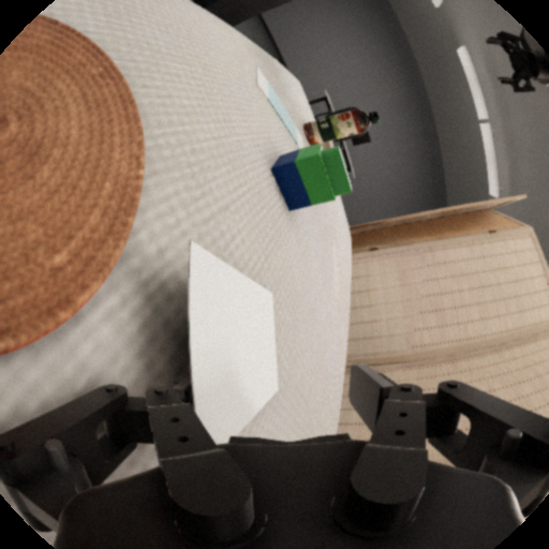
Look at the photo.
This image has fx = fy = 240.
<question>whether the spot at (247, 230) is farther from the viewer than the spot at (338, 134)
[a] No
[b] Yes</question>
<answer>a</answer>
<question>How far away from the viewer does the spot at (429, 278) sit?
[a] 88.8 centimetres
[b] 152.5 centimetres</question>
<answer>a</answer>
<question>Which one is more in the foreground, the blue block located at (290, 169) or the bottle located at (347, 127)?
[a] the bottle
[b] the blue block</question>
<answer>b</answer>
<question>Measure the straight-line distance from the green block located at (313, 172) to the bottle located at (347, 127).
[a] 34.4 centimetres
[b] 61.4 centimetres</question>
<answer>a</answer>
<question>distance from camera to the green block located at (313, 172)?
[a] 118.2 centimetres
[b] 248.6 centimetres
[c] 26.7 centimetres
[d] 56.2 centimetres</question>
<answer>c</answer>
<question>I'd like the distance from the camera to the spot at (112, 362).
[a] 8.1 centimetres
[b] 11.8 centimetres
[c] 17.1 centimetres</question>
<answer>a</answer>
